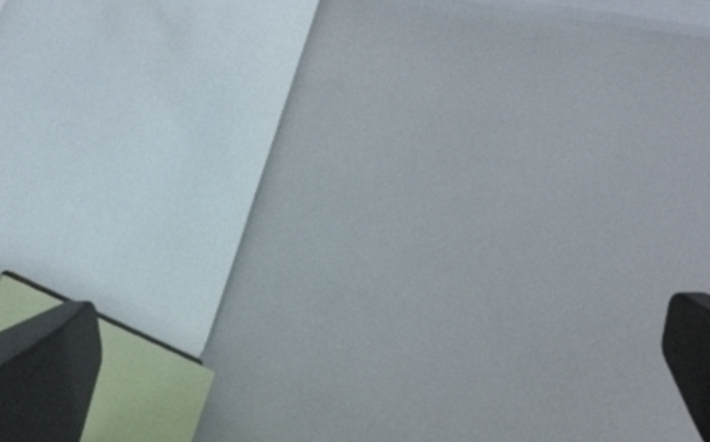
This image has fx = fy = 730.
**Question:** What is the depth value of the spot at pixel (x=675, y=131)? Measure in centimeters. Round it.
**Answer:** ~80 cm

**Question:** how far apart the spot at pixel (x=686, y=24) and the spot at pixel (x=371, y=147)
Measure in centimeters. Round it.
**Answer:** ~37 cm

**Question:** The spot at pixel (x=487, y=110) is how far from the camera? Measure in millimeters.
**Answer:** ~840 mm

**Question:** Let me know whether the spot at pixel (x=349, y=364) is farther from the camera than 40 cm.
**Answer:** Yes

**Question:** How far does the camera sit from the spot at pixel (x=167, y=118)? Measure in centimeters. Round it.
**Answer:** ~58 cm

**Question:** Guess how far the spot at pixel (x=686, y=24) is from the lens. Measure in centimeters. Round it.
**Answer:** ~84 cm

